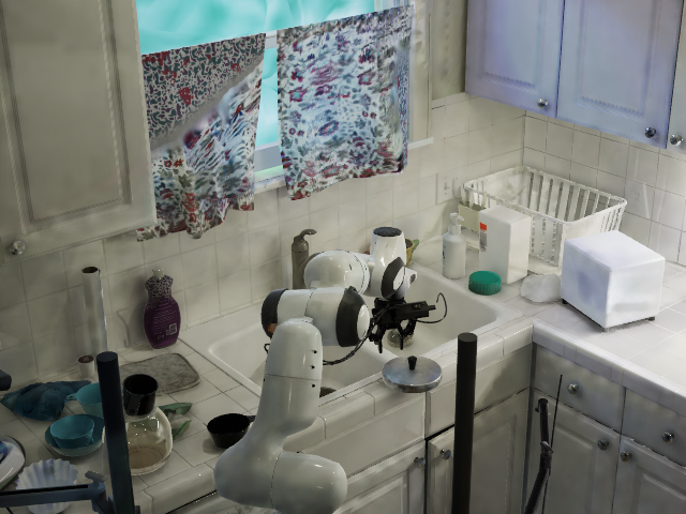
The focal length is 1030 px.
Q1. depth of the white container located at (500, 253)
Round it. Don't use digits.
A1. three hundred thirteen centimetres

Q2. What distance is the white tube located at (94, 305) from the camera at? Round it. Don't use digits.
A2. two hundred sixty-five centimetres

Q3. How far apart, point to point, are the cabinet door located at (532, 54) and the white tube located at (94, 305)? Round it. Don't use digits.
A3. one hundred forty-seven centimetres

Q4. In this picture, how far from the camera is the cabinet door located at (532, 54)? Round it. Don't use digits.
A4. three hundred seven centimetres

Q5. quick q: the floral curtain located at (319, 72) under 150 centimetres from the cam? Reply YES or NO.
A5. NO

Q6. Distance to the surface at (489, 233) exceeds distance to the surface at (132, 65) by how much? Round it. Don't use digits.
A6. ninety-two centimetres

